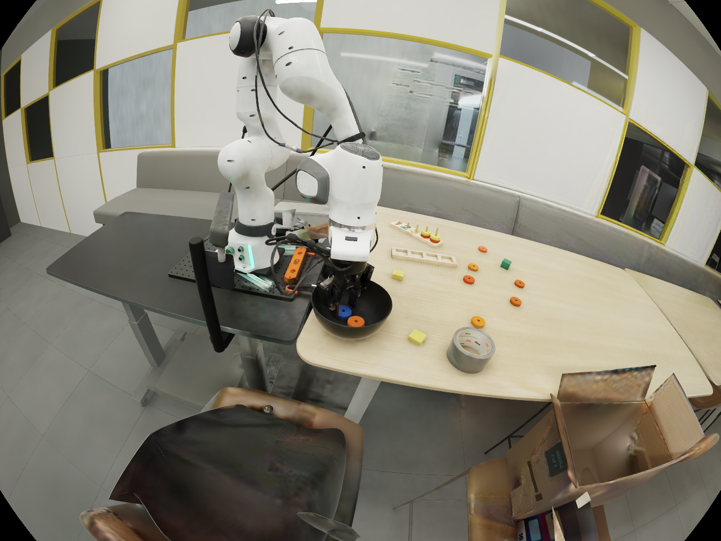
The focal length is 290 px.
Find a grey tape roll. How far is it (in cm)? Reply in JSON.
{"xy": [476, 365], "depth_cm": 52.7}
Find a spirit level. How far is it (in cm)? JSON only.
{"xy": [299, 254], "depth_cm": 98.5}
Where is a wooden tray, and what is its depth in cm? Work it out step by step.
Position in the image: (449, 258)
Opposite edges: (391, 252), (456, 262)
Size in the image = √((456 − 391)² + (262 − 252)²) = 66 px
Actual size ≈ 21.7 cm
Distance = focal length × actual size / size in the image = 290 × 21.7 / 66 = 95.3 cm
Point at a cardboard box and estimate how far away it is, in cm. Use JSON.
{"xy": [628, 462], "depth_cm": 41.4}
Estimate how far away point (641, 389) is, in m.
0.447
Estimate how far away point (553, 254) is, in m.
1.136
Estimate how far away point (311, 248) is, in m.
0.480
